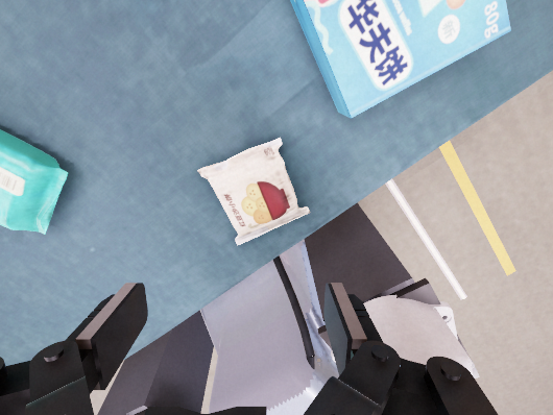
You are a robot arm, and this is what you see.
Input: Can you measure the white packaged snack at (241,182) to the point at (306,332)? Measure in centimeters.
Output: Close to 30.1 centimeters.
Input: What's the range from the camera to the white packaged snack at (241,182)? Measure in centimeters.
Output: 29.1 centimeters.
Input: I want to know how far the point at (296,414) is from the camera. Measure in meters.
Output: About 0.460 meters from the camera.
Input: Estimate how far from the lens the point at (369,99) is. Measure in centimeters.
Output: Estimated at 23.9 centimeters.
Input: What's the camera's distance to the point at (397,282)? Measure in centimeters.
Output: 39.7 centimeters or so.
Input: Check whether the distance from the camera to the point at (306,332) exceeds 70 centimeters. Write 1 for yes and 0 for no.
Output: 0
